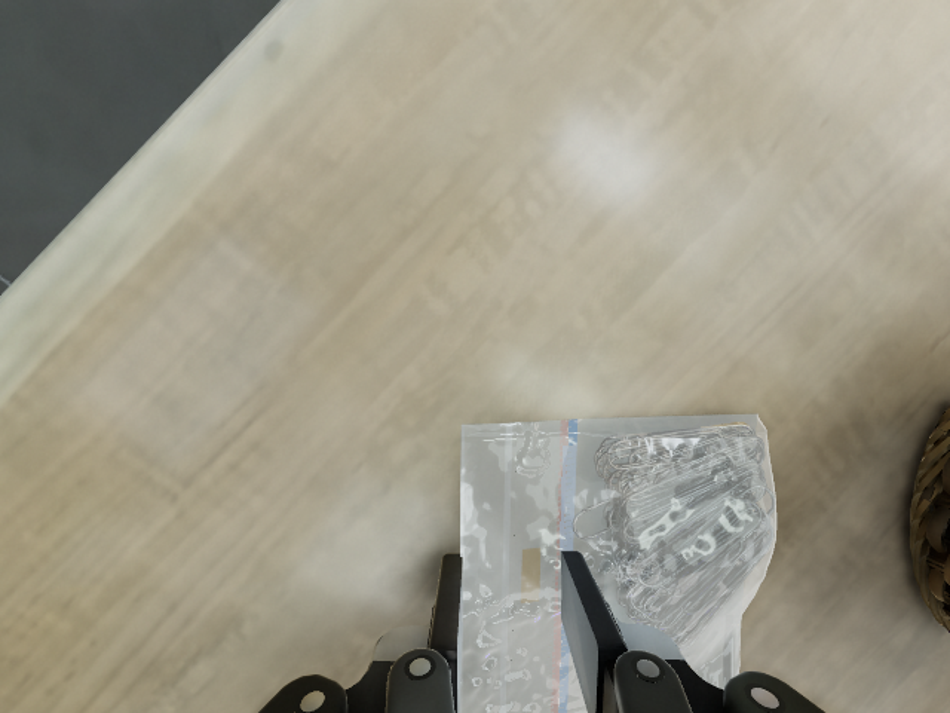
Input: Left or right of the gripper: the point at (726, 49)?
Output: Pretty sure it's right.
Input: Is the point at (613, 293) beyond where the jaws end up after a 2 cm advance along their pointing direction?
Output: No
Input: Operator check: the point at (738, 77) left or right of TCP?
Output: Right!
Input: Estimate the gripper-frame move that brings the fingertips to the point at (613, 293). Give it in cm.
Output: You'd move 3.1 cm right, 8.9 cm up and 0.7 cm forward.
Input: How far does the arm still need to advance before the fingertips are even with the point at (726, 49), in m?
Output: About 0.010 m, forward only.
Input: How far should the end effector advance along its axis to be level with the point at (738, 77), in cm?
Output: Estimated 1.0 cm.
